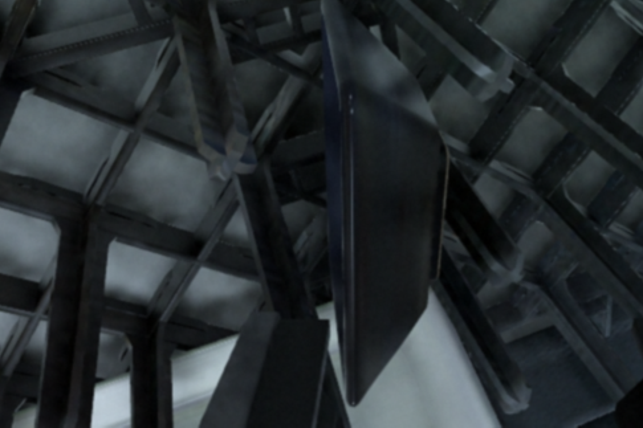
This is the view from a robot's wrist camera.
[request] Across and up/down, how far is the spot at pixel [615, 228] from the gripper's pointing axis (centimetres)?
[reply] 8.1 cm right / 7.8 cm down
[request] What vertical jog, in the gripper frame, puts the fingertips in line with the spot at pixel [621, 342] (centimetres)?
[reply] 14.2 cm down
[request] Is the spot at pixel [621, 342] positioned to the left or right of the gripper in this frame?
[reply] right
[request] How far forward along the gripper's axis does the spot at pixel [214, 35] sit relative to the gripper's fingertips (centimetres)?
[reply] 7.2 cm
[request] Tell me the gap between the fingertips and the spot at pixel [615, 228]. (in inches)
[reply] 8.0 in
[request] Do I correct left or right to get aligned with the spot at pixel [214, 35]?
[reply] left
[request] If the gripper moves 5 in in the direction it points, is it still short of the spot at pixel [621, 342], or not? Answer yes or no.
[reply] yes
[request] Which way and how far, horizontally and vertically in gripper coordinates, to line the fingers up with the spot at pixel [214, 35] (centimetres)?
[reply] 5.6 cm left / 3.3 cm up
